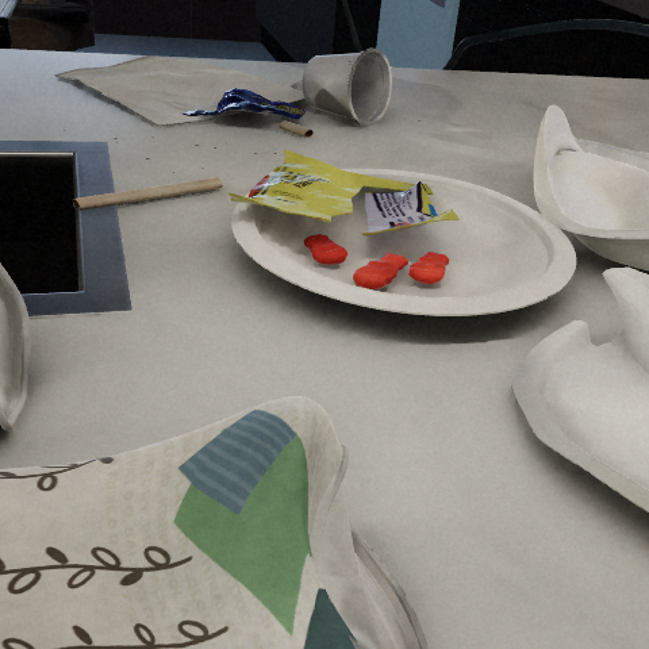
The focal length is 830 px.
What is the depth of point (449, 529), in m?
0.230
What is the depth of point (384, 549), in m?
0.220
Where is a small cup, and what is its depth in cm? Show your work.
Position in the image: (323, 79)
Edge pixels: (303, 87), (392, 87)
Size in the image = 392 - 303 = 89 px
Actual size: about 6.0 cm
Depth = focal length * actual size / size in the image = 830 * 6.0 / 89 = 56.0 cm
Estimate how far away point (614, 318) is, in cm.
35.4
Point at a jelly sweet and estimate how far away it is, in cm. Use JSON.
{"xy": [436, 261], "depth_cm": 35.9}
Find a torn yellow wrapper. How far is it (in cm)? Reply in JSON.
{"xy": [394, 212], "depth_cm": 39.4}
